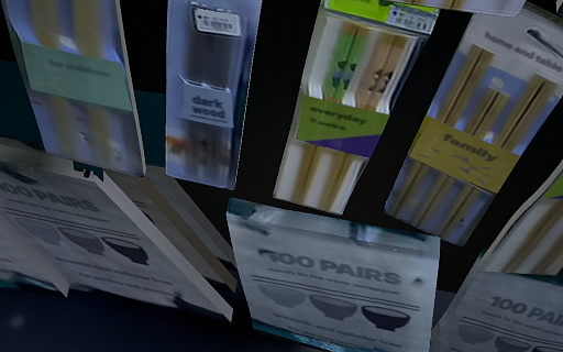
Find the real distance, not the image one, between the point at 15,76 and the point at 0,250. Answer: ~0.218m
Find the real distance, not the image one, between the point at 14,112 and the point at 47,250. Answer: ~0.209m
Find the real distance, not the image one, between the point at 178,221 and the point at 148,119. Answer: ~0.165m
Which has the larger depth value, the point at 14,112 or the point at 0,250? Answer: The point at 0,250
Distance of the point at 0,124 from the lens? Answer: ~0.785m
Which is closer to where the photo was taken from, the point at 47,250 or the point at 148,119? Answer: The point at 148,119
please estimate depth for the point at 15,76 Answer: ~0.823m
Report the depth value at the point at 178,221. Answer: ~0.936m
